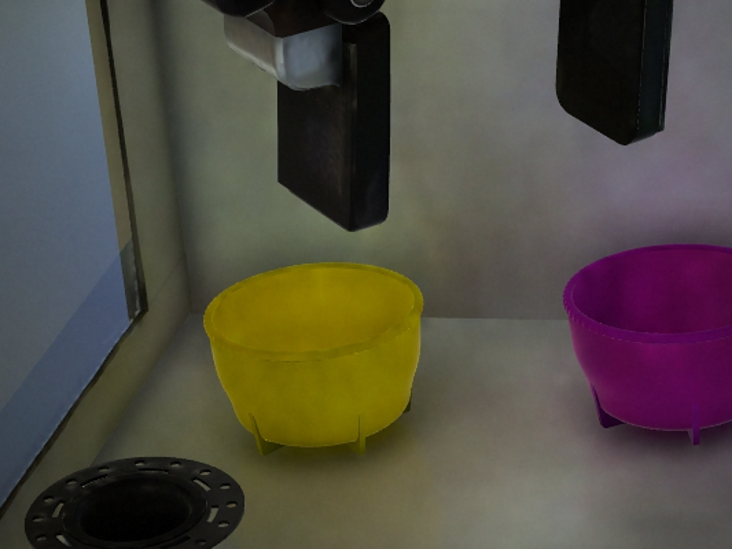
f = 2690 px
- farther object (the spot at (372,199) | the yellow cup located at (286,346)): The yellow cup located at (286,346).
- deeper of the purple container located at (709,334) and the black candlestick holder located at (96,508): The purple container.
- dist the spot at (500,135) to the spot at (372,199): 33.2 centimeters.
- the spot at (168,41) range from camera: 77.0 centimeters.
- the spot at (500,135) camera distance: 75.9 centimeters.
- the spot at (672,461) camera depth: 69.4 centimeters.
